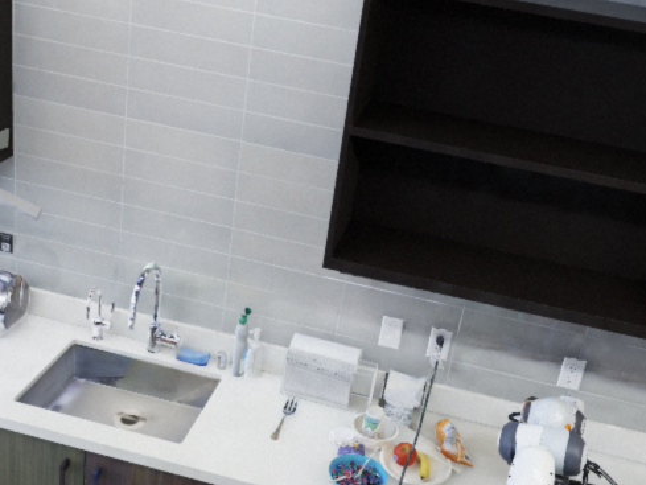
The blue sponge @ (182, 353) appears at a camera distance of 3.12m.
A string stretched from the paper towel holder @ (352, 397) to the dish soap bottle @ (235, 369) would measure 0.42m.
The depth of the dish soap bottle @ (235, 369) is 3.05m.
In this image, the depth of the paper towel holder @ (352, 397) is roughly 2.95m.
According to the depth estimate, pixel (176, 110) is 2.83m from the camera.
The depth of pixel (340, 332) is 3.02m.
